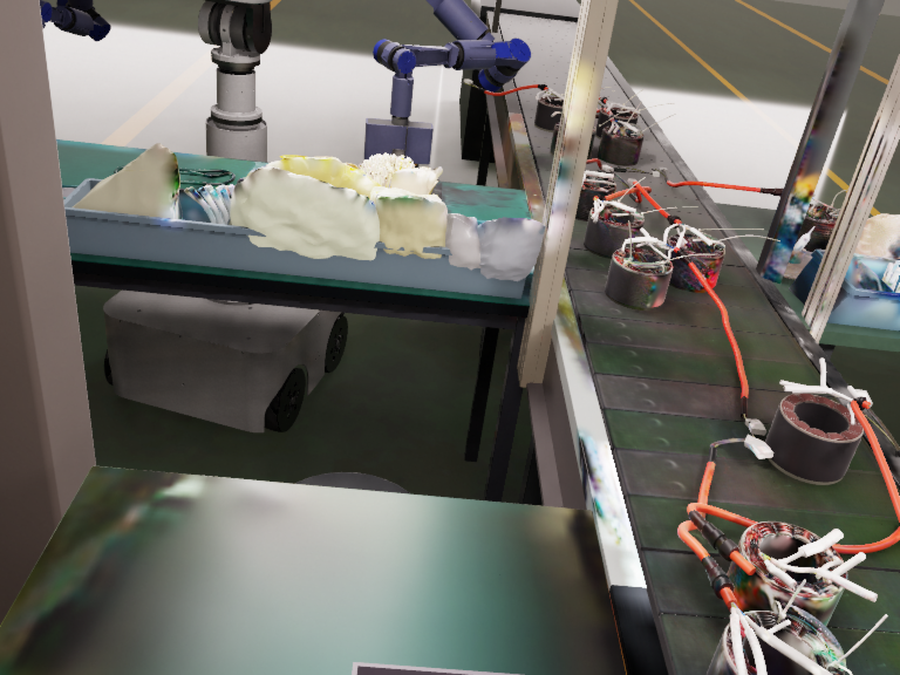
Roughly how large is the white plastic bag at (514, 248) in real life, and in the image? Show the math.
Real span ≈ 10.9 cm
Endpoints: (479, 247), (540, 250)
Span in pixels = √((540 − 479)² + (250 − 247)²) = 61 px
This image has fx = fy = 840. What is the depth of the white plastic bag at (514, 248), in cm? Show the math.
Distance from the camera = focal length × real span / span in pixels = 840 × 10.9 / 61 = 150.1 cm
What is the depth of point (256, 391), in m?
2.29
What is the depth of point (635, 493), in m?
1.14
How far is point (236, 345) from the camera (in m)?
2.25
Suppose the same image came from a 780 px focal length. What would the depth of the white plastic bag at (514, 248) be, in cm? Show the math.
Distance from the camera = focal length × real span / span in pixels = 780 × 10.9 / 61 = 139.4 cm
